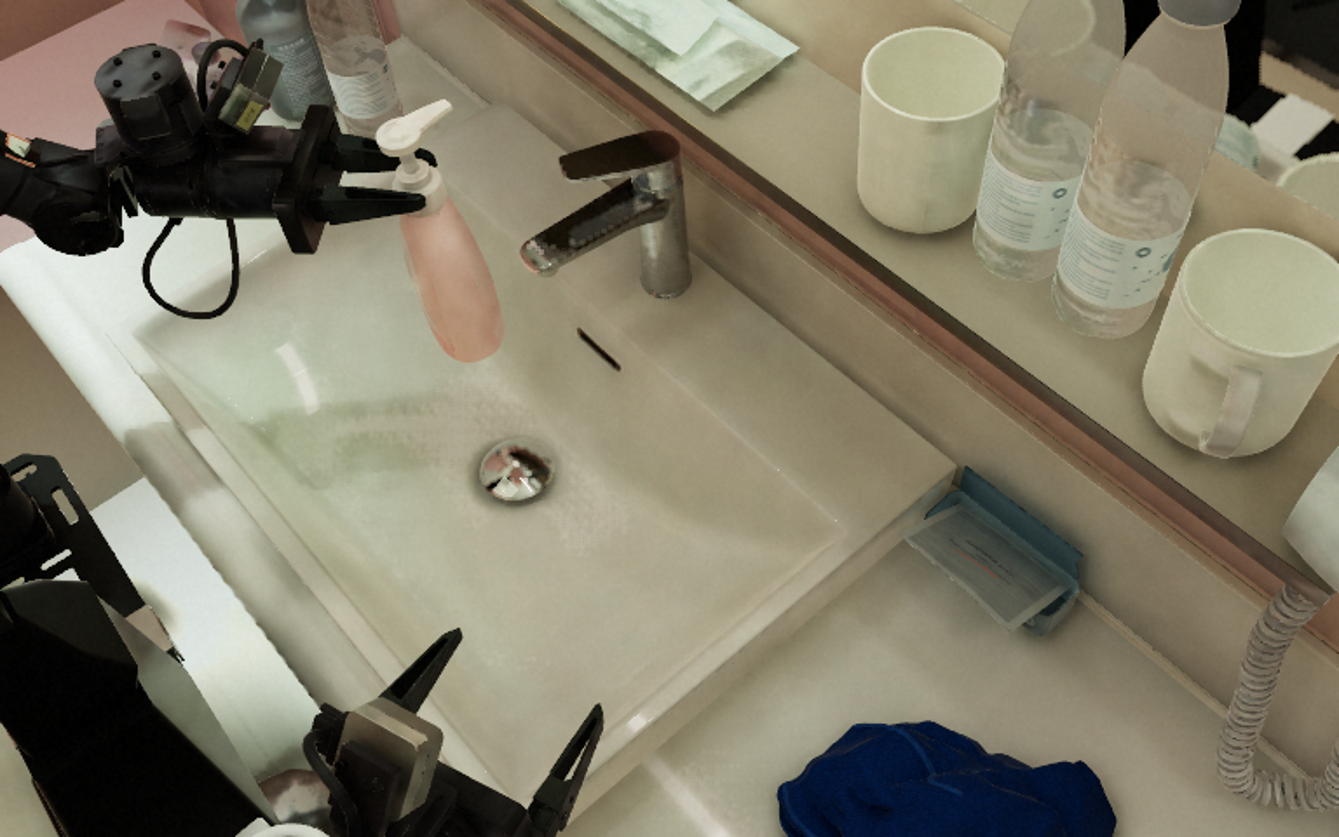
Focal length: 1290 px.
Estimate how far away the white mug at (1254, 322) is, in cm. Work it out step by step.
Physical size ≈ 12.1 cm
Endpoints: (1208, 453), (1287, 233)
Apparent size = sqrt((1287 - 1208)^2 + (453 - 233)^2) = 234 px
Distance = focal length * physical size / apparent size = 1290 * 12.1 / 234 = 66.7 cm
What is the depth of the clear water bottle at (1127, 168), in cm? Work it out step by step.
Physical size ≈ 5.7 cm
Endpoints: (1086, 156), (1199, 190)
Apparent size = sqrt((1199 - 1086)^2 + (190 - 156)^2) = 118 px
Distance = focal length * physical size / apparent size = 1290 * 5.7 / 118 = 62.3 cm
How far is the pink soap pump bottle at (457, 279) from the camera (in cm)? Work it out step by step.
Physical size ≈ 5.9 cm
Endpoints: (417, 298), (487, 266)
Apparent size = sqrt((487 - 417)^2 + (298 - 266)^2) = 77 px
Distance = focal length * physical size / apparent size = 1290 * 5.9 / 77 = 98.8 cm
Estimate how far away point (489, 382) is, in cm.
119.8
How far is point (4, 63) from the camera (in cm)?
207.9
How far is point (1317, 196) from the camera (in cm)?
61.8
